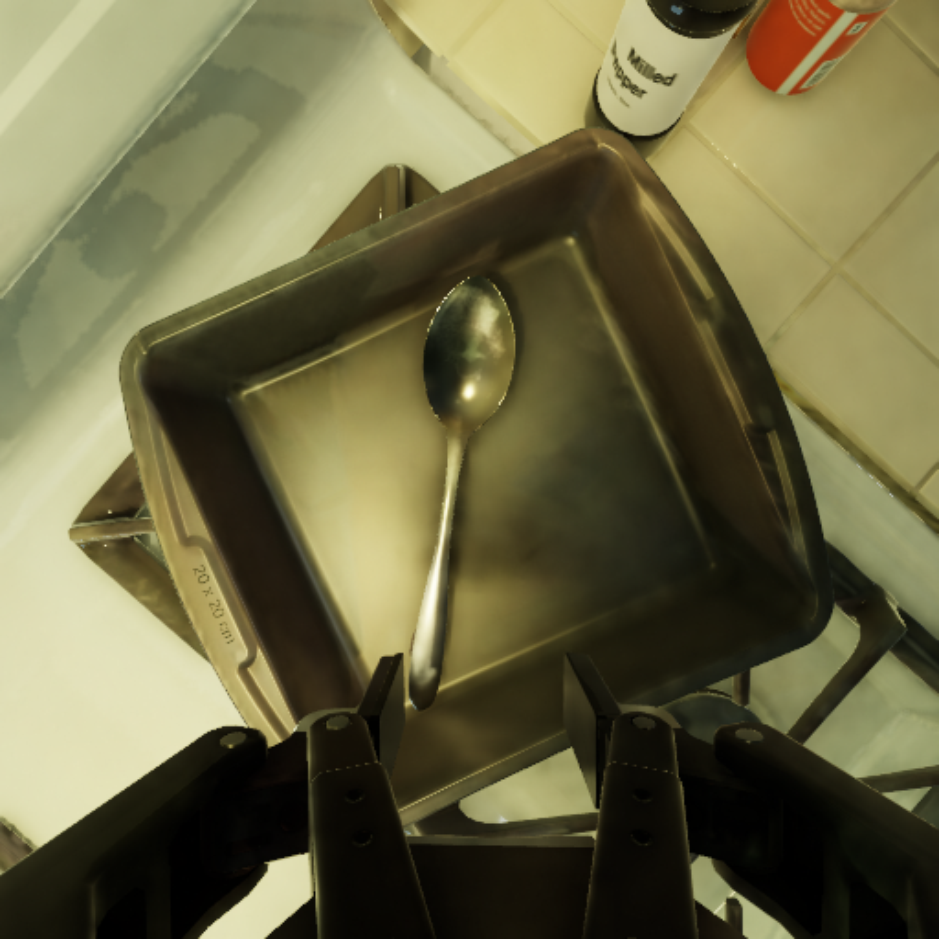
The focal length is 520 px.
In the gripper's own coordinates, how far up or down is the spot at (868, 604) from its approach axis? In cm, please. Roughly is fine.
Go 1cm down.
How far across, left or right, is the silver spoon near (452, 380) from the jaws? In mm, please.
Estimate: 12mm to the left.
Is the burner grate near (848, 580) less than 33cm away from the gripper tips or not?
yes
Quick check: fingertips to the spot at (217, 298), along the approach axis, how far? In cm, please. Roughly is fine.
5cm along the approach axis.
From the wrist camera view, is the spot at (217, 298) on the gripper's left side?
yes
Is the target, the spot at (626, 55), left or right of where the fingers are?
Right, that's it.
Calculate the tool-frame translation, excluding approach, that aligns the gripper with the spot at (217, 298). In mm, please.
Go 99mm to the left and 126mm up.
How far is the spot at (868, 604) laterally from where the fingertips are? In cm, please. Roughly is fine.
20cm to the right, more or less.
